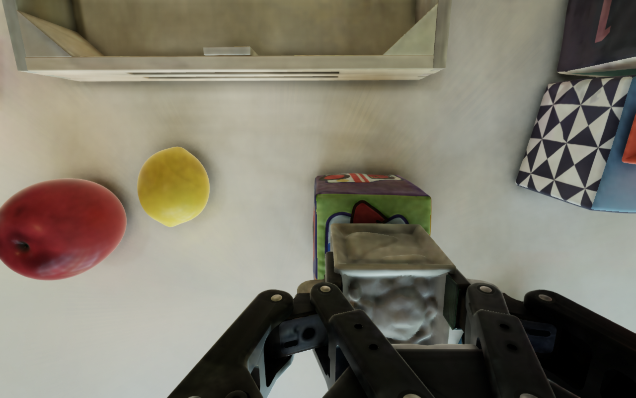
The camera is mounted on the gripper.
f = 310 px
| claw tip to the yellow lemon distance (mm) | 164 |
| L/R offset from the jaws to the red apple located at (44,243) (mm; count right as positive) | -222 |
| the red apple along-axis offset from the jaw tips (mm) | 39 |
